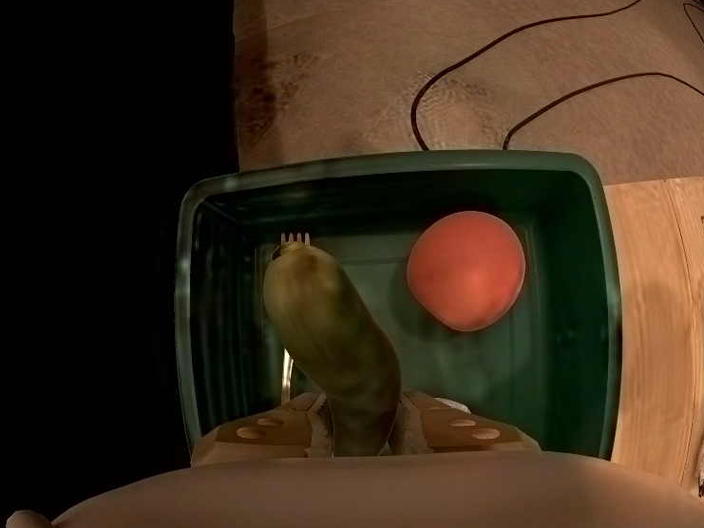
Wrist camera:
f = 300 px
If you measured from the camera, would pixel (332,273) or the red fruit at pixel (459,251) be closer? pixel (332,273)
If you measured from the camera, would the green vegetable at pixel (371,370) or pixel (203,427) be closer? green vegetable at pixel (371,370)
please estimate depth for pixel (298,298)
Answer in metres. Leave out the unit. 0.085
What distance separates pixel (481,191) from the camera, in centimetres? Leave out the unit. 17.5
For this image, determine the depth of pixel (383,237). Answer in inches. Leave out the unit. 8.8
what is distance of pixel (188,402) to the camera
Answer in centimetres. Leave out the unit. 14.7
